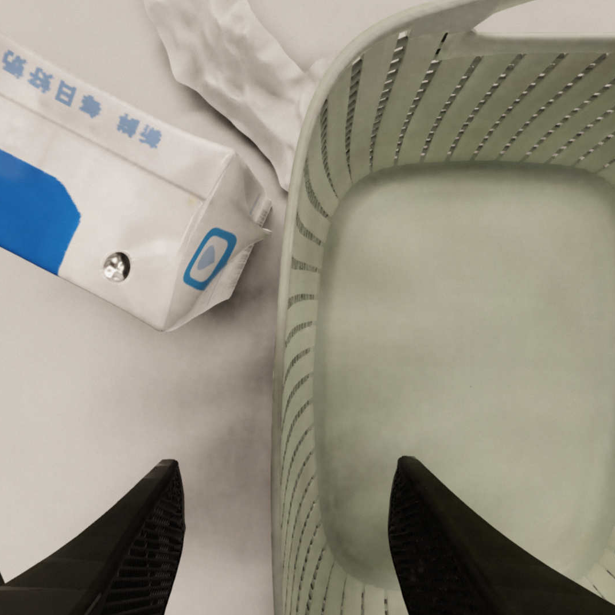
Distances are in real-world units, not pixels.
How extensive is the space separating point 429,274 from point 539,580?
0.453 feet

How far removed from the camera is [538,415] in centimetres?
20.3

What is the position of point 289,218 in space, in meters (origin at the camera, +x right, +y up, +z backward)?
(-0.004, 0.019, -0.104)

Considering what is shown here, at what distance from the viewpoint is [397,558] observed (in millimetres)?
111

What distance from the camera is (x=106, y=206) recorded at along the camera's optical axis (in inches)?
3.62

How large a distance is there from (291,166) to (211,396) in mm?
100

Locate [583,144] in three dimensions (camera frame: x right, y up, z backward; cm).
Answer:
(9.9, 5.8, -17.8)

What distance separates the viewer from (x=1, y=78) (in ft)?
0.304

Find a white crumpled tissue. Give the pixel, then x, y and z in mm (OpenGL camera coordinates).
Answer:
(248, 71), at (-21, 82, -169)

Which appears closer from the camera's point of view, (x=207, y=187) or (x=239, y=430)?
(x=207, y=187)

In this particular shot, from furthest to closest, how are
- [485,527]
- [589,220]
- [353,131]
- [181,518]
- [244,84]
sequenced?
1. [589,220]
2. [244,84]
3. [353,131]
4. [181,518]
5. [485,527]

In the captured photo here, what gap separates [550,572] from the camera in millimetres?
73

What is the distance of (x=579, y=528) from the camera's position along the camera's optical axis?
0.210m

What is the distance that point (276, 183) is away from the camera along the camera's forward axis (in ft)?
0.645

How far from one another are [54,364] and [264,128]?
5.15 inches

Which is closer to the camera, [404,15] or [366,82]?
[404,15]

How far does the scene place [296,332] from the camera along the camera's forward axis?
0.167 meters

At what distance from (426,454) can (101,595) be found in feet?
0.523
